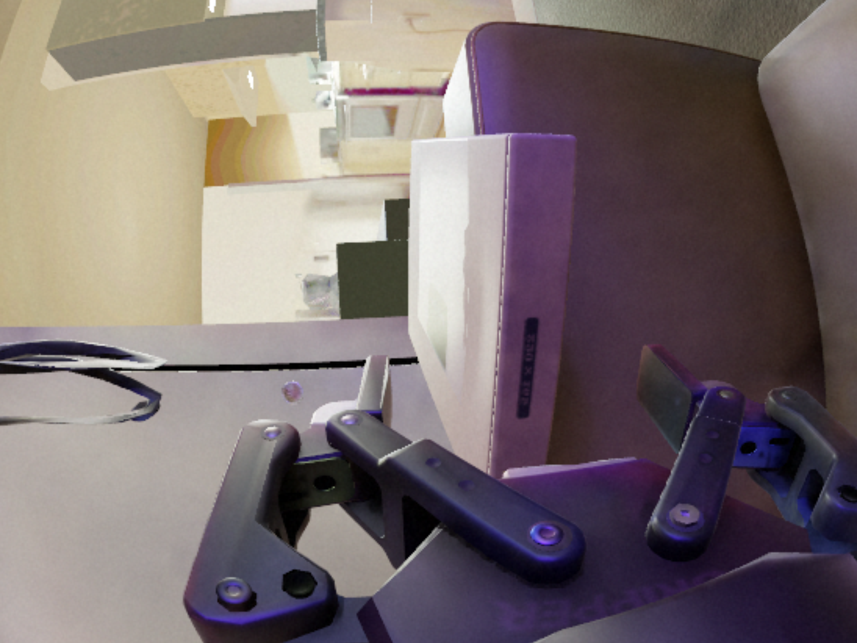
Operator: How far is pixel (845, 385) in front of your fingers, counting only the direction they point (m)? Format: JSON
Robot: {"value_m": 0.068}
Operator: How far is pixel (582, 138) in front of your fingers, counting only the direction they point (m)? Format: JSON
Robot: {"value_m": 0.151}
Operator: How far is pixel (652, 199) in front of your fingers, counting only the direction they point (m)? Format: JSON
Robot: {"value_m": 0.140}
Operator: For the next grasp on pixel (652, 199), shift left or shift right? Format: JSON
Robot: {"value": "right"}
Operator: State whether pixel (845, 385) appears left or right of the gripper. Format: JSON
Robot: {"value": "right"}
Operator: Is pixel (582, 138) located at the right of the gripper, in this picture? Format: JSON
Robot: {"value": true}
